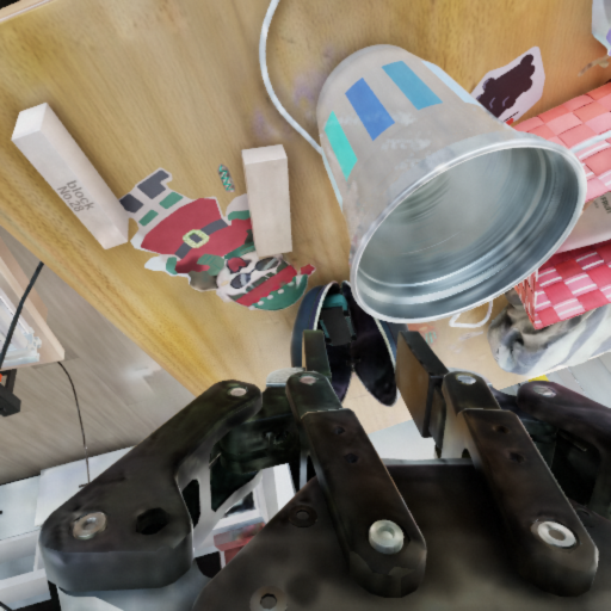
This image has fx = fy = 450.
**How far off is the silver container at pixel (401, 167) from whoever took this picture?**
Roughly 166 millimeters from the viewpoint.

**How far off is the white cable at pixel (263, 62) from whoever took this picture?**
Roughly 226 millimeters from the viewpoint.

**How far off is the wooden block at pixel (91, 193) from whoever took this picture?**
Roughly 235 millimeters from the viewpoint.

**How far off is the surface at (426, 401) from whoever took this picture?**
Roughly 134 millimeters from the viewpoint.

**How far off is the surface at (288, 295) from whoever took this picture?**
Roughly 376 millimeters from the viewpoint.

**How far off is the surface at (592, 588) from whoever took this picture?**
Roughly 66 millimeters from the viewpoint.

